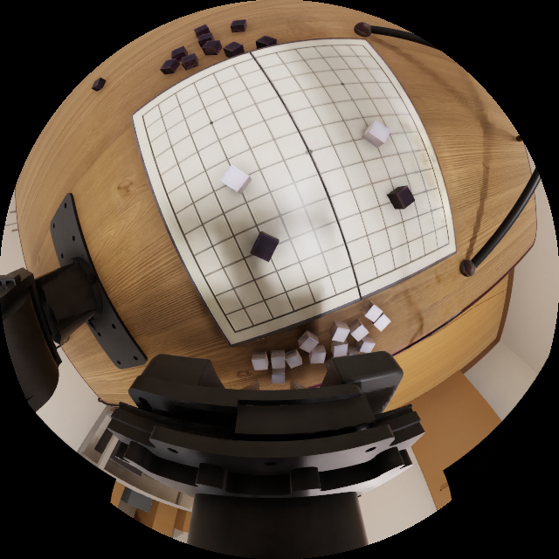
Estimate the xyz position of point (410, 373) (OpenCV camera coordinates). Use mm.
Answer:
(1049, 754, 1175)

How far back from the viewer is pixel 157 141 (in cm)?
8.2

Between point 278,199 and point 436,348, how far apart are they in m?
1.703

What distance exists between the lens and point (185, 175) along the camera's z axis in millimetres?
91

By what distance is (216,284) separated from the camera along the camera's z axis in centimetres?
11.2

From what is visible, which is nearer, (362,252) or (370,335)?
(362,252)

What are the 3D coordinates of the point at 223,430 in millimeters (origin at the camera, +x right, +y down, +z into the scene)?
(-13, 34, 33)

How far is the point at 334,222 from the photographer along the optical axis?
10.1 centimetres

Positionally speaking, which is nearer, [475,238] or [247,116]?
[247,116]

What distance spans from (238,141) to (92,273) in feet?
0.563

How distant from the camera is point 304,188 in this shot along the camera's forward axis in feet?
0.312

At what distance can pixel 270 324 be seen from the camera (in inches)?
4.76

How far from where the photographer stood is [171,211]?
0.320 ft

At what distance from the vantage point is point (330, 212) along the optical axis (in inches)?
3.91

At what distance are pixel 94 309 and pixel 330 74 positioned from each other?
26.7 centimetres

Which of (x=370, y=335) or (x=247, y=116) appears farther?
(x=370, y=335)

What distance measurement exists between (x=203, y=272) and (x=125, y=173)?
0.108 m
